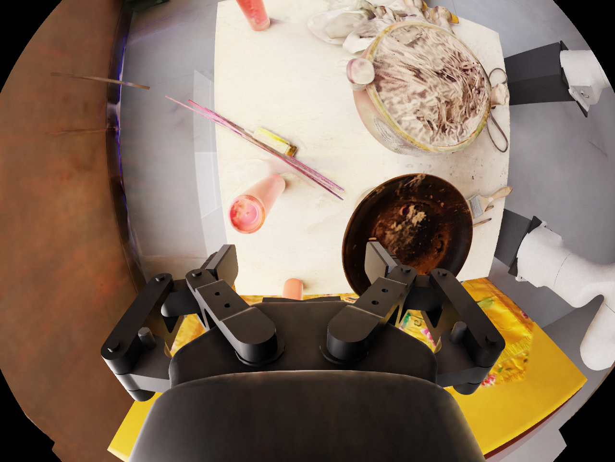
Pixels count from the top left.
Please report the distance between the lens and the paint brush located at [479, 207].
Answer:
Approx. 0.381m
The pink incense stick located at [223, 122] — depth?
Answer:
Approx. 0.343m
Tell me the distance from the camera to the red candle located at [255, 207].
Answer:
Approx. 0.216m
